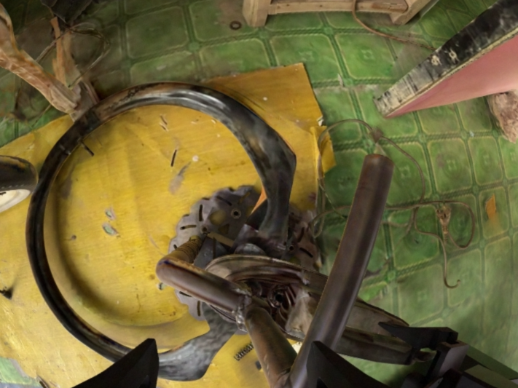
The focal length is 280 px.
Please tell me if, in the camera image, the end effector must shift up or down to be aimed at the rusty metal contraption at (293, 380).
Options: down | up
Answer: down
Is the large curved dark tube at (268, 226) on the left or right of the gripper as seen in the photo?
Options: left | right
Answer: right
How deep is the large curved dark tube at (268, 226) relative to the fingertips, in the gripper's pointing direction?
Options: 57.3 centimetres | 27.9 centimetres | 117.4 centimetres
Answer: 27.9 centimetres
Quick one: lateral offset from the jaws to the rusty metal contraption at (293, 380)?
Options: right 2.9 centimetres | left 2.9 centimetres
Answer: right 2.9 centimetres
The spot at pixel (347, 337) left of the gripper?
Options: No | Yes
Answer: No
Where does the spot at pixel (368, 338) sit laterally compared with the fingertips?
Options: right 14.2 centimetres | left 14.2 centimetres
Answer: right 14.2 centimetres
